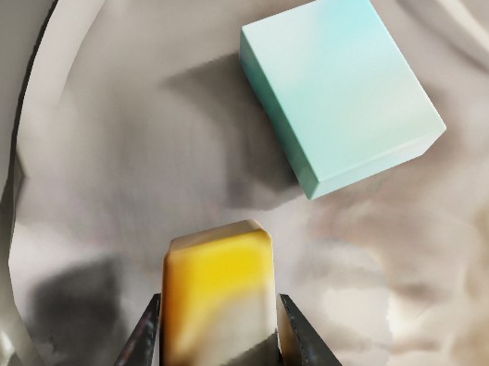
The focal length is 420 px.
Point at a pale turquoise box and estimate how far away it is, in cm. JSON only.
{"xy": [381, 110], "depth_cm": 10.1}
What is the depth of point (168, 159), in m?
0.130
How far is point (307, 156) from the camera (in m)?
0.103
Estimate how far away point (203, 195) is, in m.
0.125
